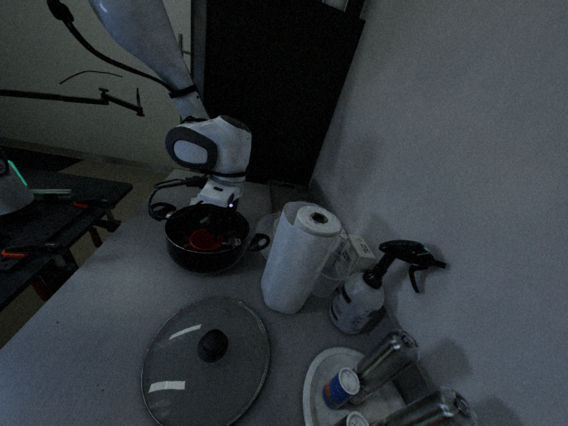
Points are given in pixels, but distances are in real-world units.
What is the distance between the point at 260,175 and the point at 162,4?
90.0cm

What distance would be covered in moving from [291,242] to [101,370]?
42.3 cm

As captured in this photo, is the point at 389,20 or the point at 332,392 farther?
the point at 389,20

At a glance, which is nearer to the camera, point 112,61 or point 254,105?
point 112,61

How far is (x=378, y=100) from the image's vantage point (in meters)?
0.70

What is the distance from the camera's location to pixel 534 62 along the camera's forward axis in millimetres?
314

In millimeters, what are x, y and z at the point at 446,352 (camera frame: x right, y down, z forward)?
(311, 266, 376)

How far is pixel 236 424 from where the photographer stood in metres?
0.35

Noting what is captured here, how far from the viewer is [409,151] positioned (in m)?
0.53

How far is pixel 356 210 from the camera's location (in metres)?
0.74

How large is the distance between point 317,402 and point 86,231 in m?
0.74

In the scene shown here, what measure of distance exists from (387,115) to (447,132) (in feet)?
0.82

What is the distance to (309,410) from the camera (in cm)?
37.0

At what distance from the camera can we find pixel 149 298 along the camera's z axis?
0.49 m

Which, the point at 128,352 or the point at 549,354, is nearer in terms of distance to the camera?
the point at 549,354

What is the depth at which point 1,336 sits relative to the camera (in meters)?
1.03

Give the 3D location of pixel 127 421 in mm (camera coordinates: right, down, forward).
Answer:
(-254, 340, 320)
